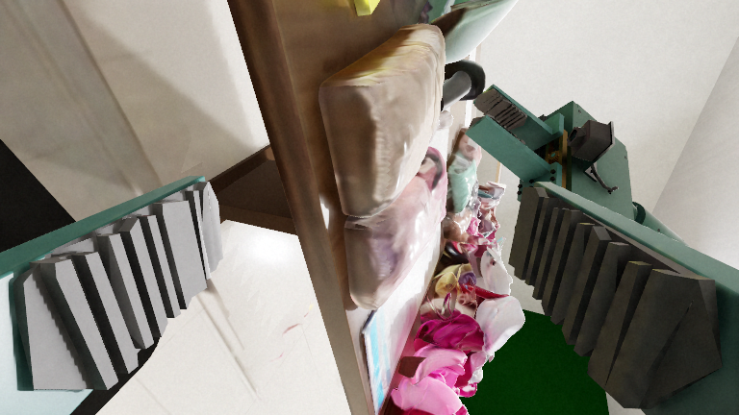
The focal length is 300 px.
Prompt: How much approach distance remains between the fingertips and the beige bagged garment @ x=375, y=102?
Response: around 14.2 cm

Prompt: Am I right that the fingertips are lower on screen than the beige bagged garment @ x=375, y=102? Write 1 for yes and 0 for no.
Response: 1

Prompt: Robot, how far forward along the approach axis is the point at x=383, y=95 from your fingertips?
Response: around 14.4 cm

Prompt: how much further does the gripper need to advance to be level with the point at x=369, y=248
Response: around 17.2 cm

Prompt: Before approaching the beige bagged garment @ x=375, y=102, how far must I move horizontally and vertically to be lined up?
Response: 0.2 cm to the right and 2.7 cm up

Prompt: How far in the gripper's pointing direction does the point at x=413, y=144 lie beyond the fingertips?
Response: around 17.2 cm

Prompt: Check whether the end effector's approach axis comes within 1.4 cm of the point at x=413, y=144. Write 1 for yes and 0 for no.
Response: 0

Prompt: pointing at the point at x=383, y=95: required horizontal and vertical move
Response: 0.8 cm to the right and 3.1 cm up

